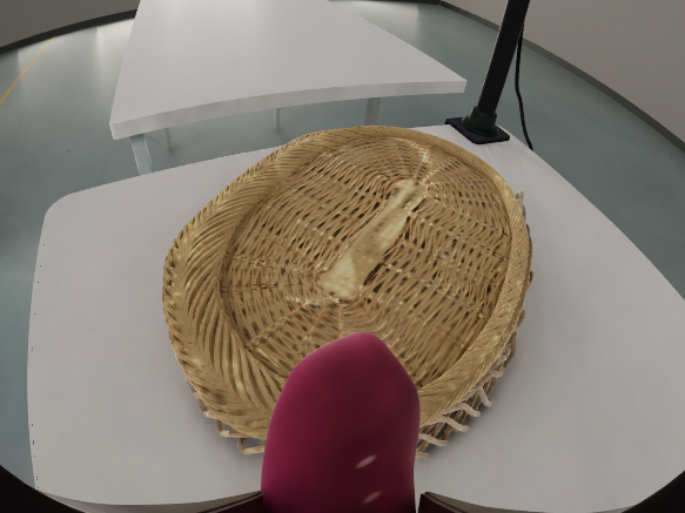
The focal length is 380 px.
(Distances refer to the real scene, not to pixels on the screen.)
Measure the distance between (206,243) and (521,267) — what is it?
0.654 ft

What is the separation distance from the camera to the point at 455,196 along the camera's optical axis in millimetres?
284

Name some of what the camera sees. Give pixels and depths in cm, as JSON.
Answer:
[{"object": "side table", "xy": [187, 38], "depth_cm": 68.3}, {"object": "purple sweet potato", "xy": [321, 498], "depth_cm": 7.9}, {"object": "brown wicker basket", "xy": [269, 267], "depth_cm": 22.2}]

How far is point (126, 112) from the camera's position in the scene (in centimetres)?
45.1

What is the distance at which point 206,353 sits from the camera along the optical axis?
6.88 inches

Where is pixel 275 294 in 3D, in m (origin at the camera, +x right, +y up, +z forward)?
(-0.037, -0.021, 0.210)

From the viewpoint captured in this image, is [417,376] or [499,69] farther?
[499,69]

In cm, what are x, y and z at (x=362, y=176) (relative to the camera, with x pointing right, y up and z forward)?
(1.5, 6.1, 29.0)

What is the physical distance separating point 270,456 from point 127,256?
0.26 meters

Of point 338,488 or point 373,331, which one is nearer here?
point 338,488

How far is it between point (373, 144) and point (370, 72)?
35.0 centimetres

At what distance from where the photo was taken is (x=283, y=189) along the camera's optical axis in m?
0.27

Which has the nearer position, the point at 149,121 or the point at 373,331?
the point at 373,331

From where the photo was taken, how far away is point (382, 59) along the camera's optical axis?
652 millimetres

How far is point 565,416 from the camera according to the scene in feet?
0.75

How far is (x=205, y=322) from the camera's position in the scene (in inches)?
7.29

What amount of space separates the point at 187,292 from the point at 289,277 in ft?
0.19

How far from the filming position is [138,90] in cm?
49.7
